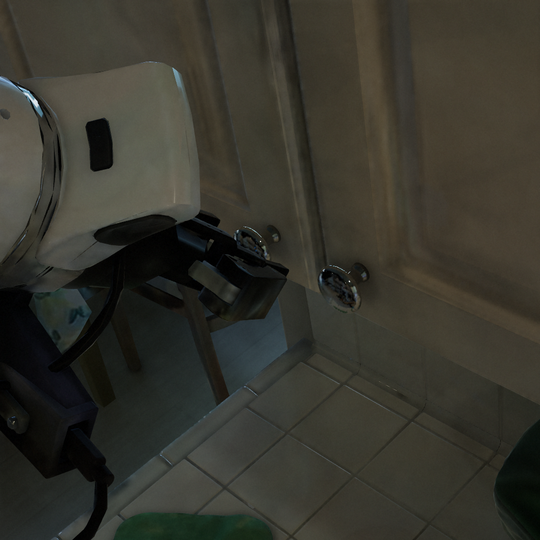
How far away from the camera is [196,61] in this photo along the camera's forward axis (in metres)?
0.553

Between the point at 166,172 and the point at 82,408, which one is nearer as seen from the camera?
the point at 166,172

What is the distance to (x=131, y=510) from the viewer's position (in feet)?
3.574

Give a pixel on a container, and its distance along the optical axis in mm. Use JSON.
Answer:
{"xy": [510, 523], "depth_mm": 784}

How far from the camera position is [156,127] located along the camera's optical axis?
1.147ft

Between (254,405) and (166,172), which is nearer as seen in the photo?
(166,172)

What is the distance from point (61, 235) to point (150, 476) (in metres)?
0.824

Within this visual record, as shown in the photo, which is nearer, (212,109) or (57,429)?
(57,429)

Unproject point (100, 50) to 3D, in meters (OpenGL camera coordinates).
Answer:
(-0.119, 0.154, -0.625)

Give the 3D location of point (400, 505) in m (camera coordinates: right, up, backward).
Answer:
(0.151, -0.273, -1.034)

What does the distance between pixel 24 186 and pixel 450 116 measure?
20.3cm

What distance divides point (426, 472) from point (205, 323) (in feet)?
3.965

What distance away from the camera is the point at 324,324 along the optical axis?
48.18 inches

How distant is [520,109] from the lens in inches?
15.44

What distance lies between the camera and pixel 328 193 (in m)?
0.526

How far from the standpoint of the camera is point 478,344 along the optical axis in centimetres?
50.0

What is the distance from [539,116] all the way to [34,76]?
1.538 ft

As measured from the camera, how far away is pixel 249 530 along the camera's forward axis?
3.374 feet
